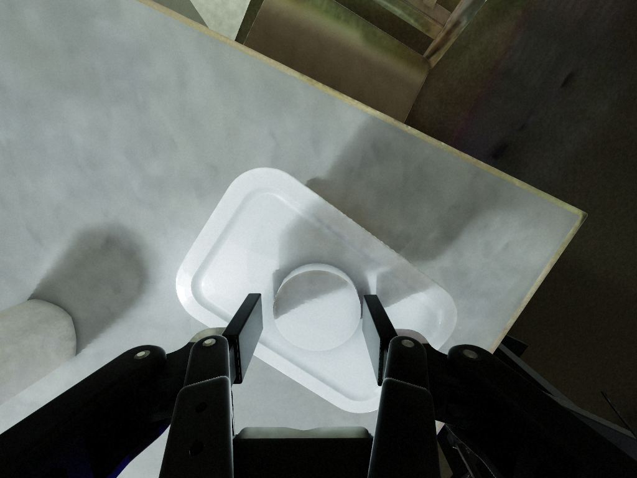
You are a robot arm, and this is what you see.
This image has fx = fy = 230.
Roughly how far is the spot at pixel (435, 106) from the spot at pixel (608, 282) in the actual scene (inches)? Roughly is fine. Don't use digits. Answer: Forty-seven inches
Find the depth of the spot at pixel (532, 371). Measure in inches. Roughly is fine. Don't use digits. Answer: Twenty-nine inches
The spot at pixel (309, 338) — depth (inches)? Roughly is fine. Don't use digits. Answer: Five inches
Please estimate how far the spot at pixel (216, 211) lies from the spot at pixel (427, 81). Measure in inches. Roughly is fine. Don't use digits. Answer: Forty-five inches
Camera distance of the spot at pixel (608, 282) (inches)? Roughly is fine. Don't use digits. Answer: Forty-three inches
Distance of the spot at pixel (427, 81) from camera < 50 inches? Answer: Yes
